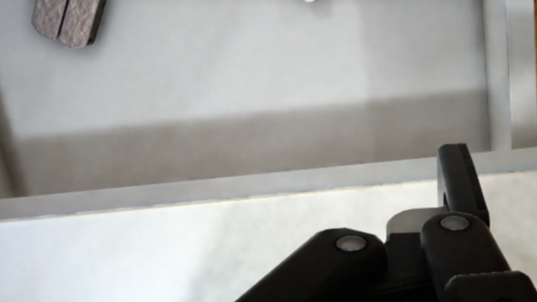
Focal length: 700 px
Right now, the spot at (69,130) is 32.8 centimeters from the gripper tips.
With the gripper as reference, the spot at (219,136) sits to the left.
With respect to the gripper tips, the lateral displacement of the spot at (397,46) is 2.2 centimeters left.
